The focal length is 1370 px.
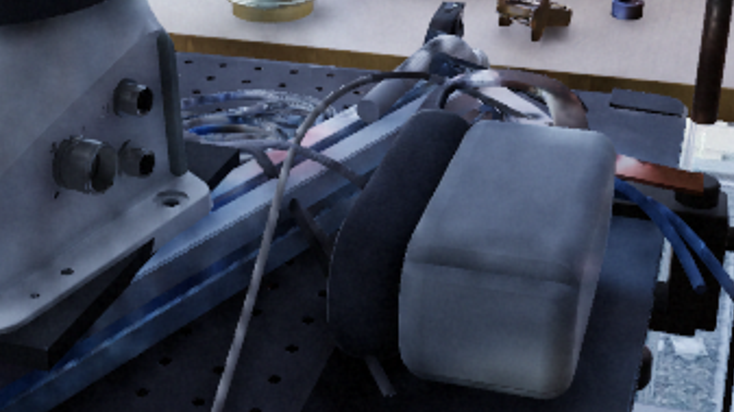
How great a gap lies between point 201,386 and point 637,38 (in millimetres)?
564

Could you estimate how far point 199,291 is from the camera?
0.62 m

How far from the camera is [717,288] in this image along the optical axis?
0.76 meters

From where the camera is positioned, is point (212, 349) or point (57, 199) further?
point (212, 349)

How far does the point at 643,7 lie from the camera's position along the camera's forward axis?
3.604ft

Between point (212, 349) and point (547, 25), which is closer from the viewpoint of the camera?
point (212, 349)

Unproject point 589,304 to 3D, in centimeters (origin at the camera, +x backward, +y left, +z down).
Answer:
(-63.0, -10.0, 4.4)

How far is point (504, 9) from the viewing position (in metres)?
1.04

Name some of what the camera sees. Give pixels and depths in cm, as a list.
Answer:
- grey rounded box (528,208): 59.8 cm

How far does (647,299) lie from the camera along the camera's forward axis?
0.68 meters

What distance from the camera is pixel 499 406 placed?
1.954 ft

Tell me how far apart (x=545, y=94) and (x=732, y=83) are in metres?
0.30

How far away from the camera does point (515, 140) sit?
66.3 cm

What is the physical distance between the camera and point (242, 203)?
0.65 m

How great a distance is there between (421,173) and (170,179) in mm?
118

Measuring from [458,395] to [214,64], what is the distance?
0.40 m

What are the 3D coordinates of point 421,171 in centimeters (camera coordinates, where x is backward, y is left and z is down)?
(-63.6, -2.5, -1.6)
